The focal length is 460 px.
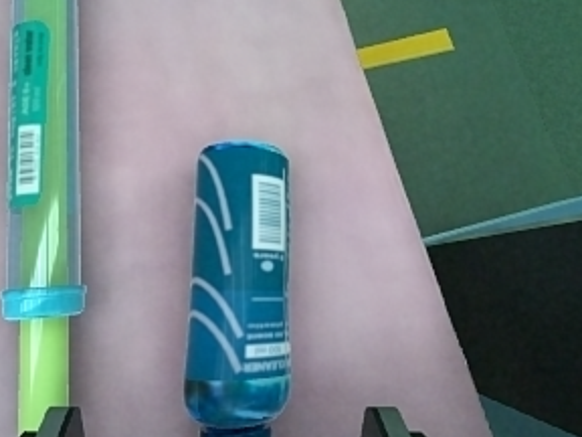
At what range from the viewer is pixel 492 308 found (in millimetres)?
413

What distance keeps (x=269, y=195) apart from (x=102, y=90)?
0.10 m

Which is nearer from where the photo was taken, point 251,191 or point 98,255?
point 251,191

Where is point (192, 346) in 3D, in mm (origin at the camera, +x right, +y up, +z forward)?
(-40, -47, 169)

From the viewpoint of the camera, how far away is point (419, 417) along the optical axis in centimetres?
20.9

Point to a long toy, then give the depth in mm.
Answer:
[45, 9], 174 mm

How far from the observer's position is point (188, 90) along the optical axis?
0.21 meters

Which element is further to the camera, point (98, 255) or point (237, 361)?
point (98, 255)

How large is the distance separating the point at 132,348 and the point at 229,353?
0.06 metres

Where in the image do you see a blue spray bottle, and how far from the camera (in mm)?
[243,239], 167 mm

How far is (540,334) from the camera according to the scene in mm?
363

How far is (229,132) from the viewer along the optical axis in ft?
0.69

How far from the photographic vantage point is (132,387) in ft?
0.62

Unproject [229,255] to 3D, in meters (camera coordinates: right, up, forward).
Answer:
(-0.026, -0.013, 0.166)

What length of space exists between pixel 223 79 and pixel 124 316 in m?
0.12

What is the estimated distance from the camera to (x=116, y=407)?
7.36 inches

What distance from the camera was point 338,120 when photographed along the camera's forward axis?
221mm

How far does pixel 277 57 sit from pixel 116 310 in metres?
0.14

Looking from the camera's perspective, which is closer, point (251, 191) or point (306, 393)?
point (251, 191)
